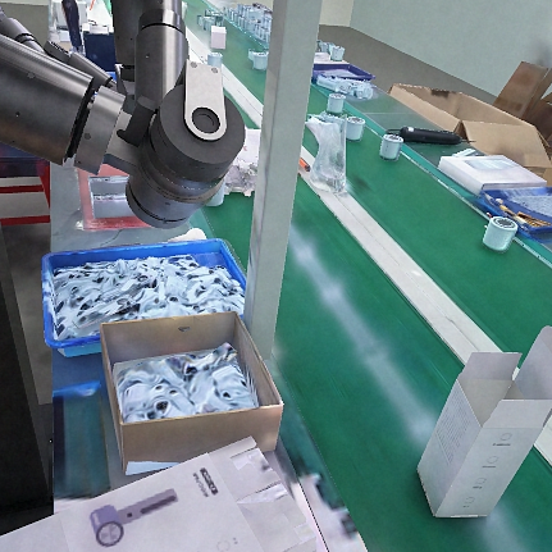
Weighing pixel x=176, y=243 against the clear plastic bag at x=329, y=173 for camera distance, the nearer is pixel x=176, y=243.
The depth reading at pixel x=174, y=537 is 19 inches.
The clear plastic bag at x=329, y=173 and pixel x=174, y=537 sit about 38 inches from each other.
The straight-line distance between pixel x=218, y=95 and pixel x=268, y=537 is 16 inches.
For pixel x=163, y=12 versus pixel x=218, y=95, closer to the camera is pixel x=218, y=95.
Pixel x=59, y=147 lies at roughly 17 inches from the camera.
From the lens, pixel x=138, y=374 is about 27 inches away.
